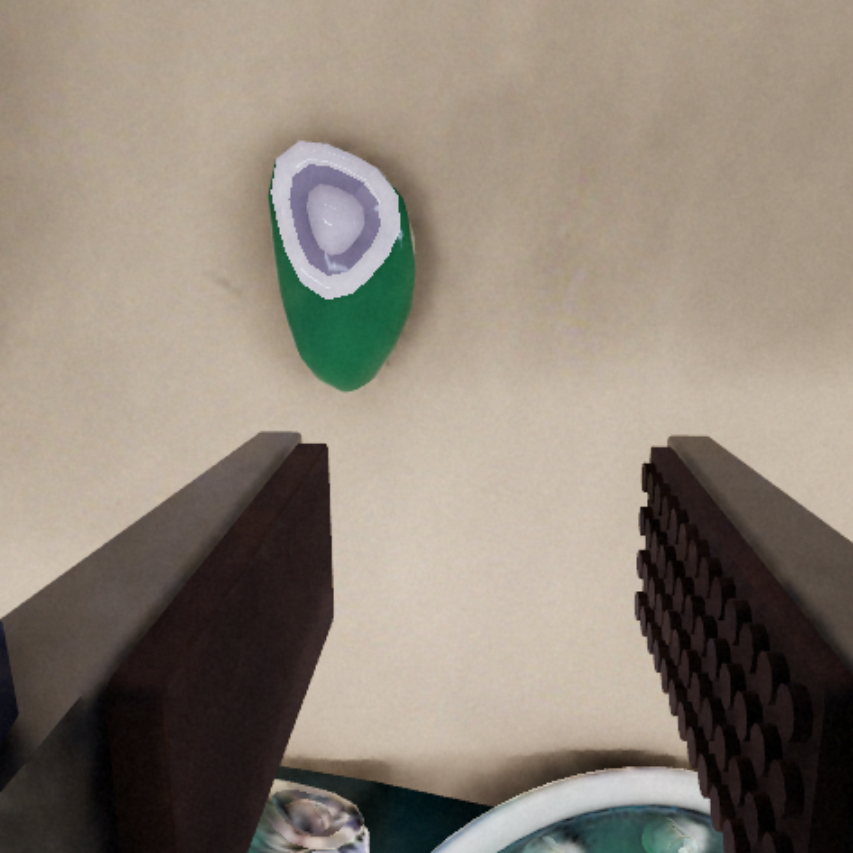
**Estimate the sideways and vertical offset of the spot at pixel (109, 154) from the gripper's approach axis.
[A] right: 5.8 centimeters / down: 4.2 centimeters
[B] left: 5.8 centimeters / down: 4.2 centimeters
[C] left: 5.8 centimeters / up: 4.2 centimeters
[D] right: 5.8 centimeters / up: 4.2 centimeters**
C

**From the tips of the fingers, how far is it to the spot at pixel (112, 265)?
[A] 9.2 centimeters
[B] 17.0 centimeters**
A

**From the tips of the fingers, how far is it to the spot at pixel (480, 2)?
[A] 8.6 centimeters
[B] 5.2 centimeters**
A

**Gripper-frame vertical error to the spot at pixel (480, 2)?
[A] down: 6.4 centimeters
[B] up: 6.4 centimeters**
B

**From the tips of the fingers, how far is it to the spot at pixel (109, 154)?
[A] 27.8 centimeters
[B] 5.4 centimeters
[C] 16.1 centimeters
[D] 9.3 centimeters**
D

